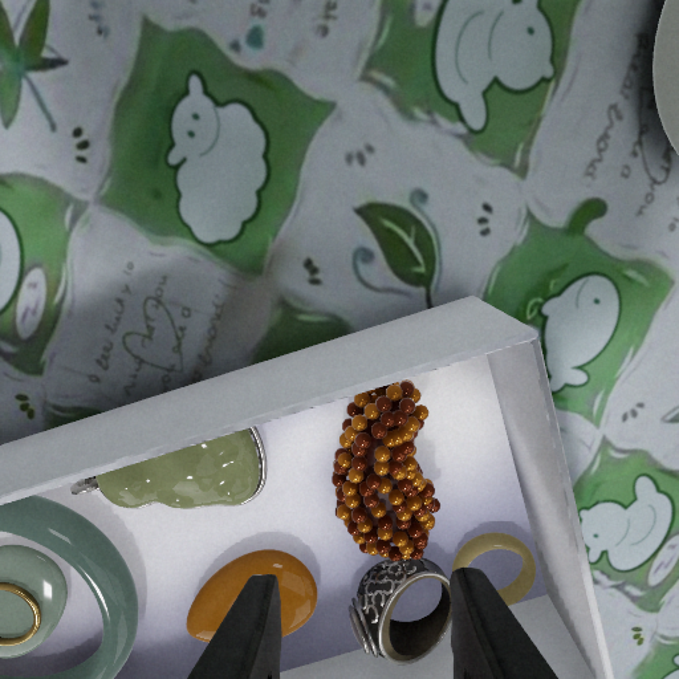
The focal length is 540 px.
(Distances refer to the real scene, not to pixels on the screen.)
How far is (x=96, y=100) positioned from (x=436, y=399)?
0.110 metres

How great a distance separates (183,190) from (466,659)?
114 millimetres

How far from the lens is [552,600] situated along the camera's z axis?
15.2 cm

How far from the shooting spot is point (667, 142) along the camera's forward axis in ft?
0.432

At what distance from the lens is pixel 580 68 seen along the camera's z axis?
12.7 cm

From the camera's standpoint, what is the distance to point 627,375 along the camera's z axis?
0.484 ft

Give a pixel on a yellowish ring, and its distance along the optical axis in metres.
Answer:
(471, 549), 0.147 metres

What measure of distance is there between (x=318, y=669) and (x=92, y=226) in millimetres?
139

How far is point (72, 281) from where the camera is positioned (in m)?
0.137

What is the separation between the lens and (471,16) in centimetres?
12.3

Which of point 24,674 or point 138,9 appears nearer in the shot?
point 138,9

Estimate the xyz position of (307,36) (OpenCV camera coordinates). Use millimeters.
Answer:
(-7, -69, 124)

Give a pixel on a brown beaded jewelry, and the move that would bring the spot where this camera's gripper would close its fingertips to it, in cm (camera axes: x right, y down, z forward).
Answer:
[370,455], offset (0.3, -1.7, 3.5)

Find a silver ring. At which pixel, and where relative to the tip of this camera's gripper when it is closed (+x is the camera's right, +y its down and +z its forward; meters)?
(432, 630), offset (0.022, 0.036, 0.053)

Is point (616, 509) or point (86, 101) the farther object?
point (616, 509)

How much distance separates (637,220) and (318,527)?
116 mm

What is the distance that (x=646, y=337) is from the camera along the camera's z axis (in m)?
0.145

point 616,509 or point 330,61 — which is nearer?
point 330,61

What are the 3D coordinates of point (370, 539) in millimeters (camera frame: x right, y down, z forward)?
(8, 51, 138)

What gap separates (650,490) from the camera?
15.7 centimetres
